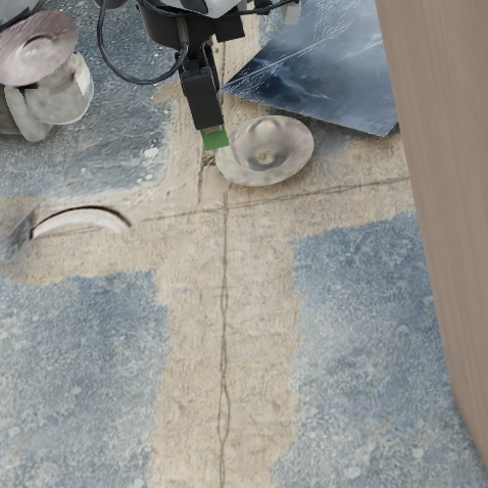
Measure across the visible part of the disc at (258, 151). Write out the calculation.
Real size ≈ 9.9 cm
Edge pixels: (215, 160), (313, 140)
Size in pixels = √((313 − 215)² + (160 − 140)²) = 100 px
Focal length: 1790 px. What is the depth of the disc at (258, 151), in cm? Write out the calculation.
Depth = focal length × real size ÷ size in pixels = 1790 × 9.9 ÷ 100 = 177.2 cm
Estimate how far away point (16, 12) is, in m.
2.009
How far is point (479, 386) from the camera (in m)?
1.357
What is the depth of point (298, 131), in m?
1.796
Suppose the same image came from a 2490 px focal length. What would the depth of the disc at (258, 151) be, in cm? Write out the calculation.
Depth = focal length × real size ÷ size in pixels = 2490 × 9.9 ÷ 100 = 246.5 cm
